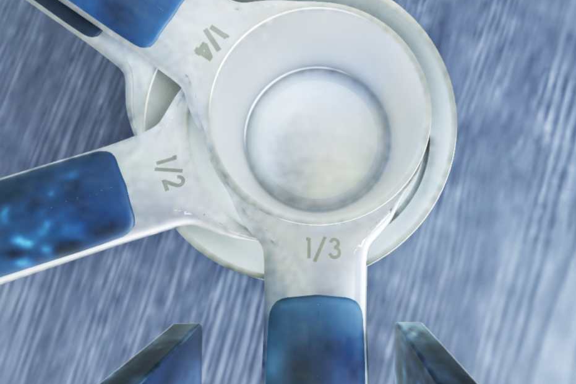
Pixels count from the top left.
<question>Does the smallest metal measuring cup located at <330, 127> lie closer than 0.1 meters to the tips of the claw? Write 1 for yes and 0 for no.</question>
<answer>1</answer>
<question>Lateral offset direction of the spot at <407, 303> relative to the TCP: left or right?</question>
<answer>Hmm, right.</answer>
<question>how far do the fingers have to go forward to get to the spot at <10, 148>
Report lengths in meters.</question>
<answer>0.046 meters from the fingertips.</answer>
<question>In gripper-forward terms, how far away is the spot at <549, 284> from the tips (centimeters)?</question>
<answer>3.8 centimeters or so.</answer>
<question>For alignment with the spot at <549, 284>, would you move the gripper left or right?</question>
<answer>The answer is right.</answer>
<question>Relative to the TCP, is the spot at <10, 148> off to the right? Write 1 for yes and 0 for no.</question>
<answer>0</answer>
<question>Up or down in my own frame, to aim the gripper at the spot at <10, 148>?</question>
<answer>Go up.</answer>
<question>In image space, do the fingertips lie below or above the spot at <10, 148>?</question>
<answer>In the photo, the fingertips are below the spot at <10, 148>.</answer>
